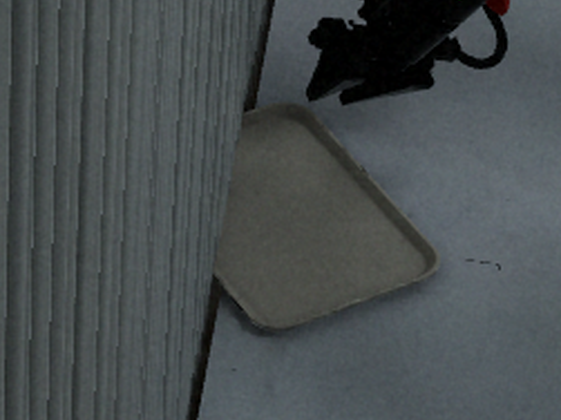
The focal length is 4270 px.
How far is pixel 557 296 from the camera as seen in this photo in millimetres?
3603

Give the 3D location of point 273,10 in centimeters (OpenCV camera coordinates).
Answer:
(-0.6, -18.2, 387.4)

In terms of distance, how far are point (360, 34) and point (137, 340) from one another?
83.5 cm

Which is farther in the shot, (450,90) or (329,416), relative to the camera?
(450,90)

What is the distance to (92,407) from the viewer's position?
2562 millimetres

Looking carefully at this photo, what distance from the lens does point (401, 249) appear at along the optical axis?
363.3 cm

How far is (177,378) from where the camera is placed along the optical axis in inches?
129.40

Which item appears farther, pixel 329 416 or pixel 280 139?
pixel 280 139

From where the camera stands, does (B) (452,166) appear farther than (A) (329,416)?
Yes

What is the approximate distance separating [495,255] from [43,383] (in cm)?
142.8

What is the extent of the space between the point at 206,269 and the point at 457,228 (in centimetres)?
27.1

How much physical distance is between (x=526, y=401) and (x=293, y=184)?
0.320m

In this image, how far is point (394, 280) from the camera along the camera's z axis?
360.2 centimetres

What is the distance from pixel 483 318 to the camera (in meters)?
3.577

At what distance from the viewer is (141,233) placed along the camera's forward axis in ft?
9.114

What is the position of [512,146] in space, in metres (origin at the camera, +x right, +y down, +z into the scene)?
(0.204, -0.056, 3.748)

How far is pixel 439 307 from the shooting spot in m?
3.584
